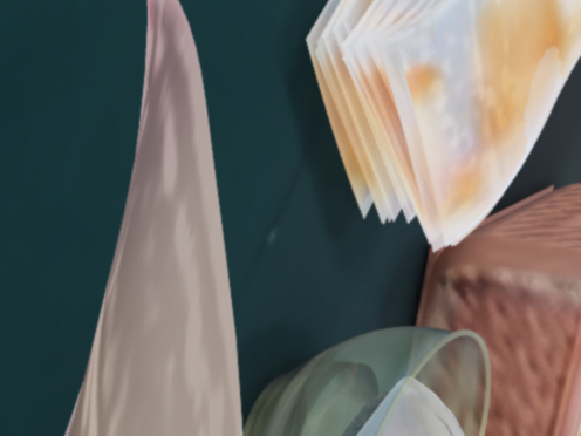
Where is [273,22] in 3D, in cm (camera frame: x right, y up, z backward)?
(-0.6, 6.4, -40.0)

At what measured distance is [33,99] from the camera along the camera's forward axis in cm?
30.6

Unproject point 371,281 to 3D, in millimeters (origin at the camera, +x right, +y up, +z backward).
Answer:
(35, -28, -527)

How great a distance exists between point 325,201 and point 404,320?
0.126 metres

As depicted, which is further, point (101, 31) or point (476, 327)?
point (476, 327)

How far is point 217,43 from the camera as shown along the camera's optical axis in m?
0.374

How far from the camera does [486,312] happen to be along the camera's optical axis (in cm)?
54.9

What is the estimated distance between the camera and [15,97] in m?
0.300

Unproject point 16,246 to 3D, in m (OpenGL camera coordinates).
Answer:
(-0.073, -0.007, -0.314)

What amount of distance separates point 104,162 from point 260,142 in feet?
0.280

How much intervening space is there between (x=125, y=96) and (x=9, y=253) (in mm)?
59

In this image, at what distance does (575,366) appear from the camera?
526 mm

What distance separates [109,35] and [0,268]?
0.070 meters

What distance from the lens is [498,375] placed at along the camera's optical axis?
21.64 inches

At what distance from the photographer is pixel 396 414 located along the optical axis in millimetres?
455

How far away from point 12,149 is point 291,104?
142 millimetres

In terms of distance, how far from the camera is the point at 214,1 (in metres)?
0.367

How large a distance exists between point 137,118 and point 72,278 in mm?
50

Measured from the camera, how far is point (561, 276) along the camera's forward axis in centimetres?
52.7
